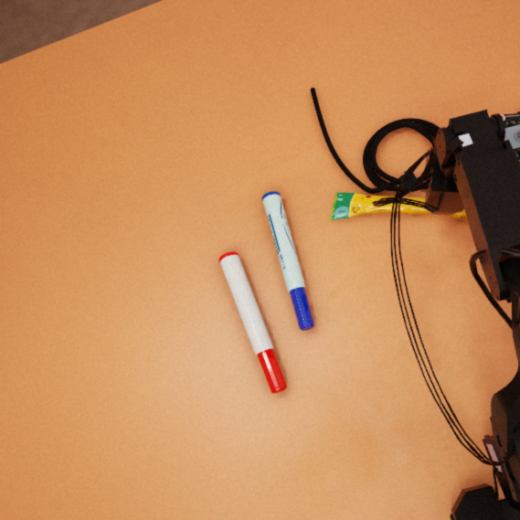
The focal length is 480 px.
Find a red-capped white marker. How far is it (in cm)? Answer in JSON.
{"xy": [254, 333], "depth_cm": 41.7}
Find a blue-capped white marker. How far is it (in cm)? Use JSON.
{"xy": [283, 238], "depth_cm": 43.6}
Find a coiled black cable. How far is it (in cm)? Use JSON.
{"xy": [370, 168], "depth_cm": 45.3}
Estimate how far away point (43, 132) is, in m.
0.533
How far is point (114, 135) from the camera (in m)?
0.517
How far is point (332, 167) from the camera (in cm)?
46.6
